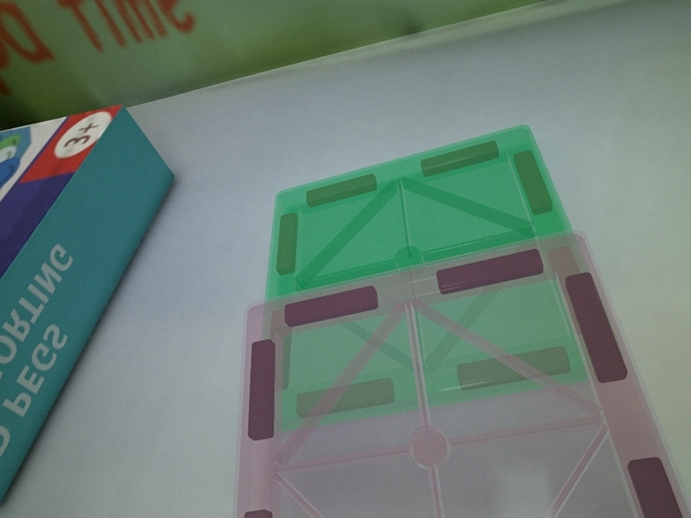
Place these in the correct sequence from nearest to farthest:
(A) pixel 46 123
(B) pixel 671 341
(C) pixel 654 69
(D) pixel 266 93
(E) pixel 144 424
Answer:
(B) pixel 671 341
(E) pixel 144 424
(C) pixel 654 69
(A) pixel 46 123
(D) pixel 266 93

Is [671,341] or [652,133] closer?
[671,341]

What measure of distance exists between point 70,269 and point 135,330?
2.5cm

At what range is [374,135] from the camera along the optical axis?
0.179 metres

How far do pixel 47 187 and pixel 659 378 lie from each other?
161mm

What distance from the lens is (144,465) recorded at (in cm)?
12.6

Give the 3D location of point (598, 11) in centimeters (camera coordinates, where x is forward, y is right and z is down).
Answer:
(18.4, 8.4, -8.3)

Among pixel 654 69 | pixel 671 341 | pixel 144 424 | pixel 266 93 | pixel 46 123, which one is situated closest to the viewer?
pixel 671 341

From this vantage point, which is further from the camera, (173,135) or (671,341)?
(173,135)

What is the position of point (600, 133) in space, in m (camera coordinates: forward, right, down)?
(0.147, 0.068, -0.033)

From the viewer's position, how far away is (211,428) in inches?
4.98

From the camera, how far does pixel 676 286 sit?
11.2cm

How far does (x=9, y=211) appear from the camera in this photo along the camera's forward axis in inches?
6.16

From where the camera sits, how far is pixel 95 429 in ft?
0.452

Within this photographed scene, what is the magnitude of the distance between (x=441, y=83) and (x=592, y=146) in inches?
2.38

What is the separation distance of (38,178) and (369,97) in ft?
0.361

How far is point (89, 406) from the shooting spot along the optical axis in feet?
0.470

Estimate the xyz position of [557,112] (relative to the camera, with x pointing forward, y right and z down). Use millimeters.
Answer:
(158, 61, -42)

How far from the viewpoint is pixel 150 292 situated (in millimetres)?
165

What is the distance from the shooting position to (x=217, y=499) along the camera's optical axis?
0.115 meters

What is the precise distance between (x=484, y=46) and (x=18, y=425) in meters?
0.183

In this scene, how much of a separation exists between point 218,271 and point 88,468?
0.060 metres

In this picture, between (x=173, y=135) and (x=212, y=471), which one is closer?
(x=212, y=471)
